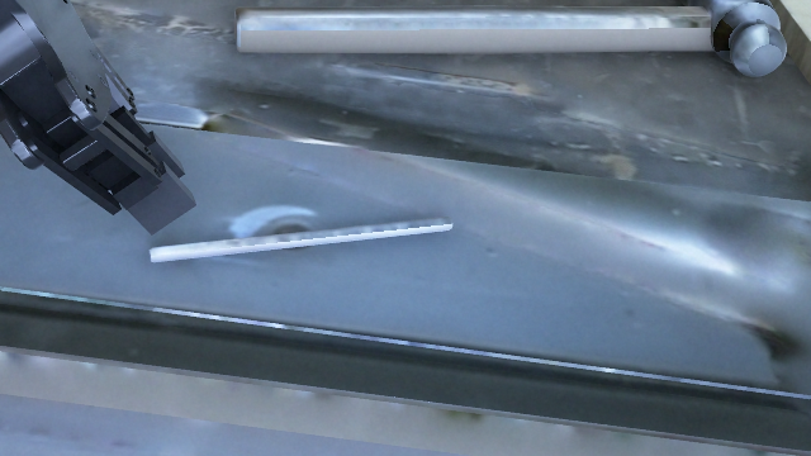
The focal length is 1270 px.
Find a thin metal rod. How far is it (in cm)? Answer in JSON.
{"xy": [241, 245], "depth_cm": 43.9}
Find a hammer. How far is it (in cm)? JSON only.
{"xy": [710, 27], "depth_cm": 60.4}
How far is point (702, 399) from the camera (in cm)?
40.7
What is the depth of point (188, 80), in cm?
54.4
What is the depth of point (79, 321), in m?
0.405
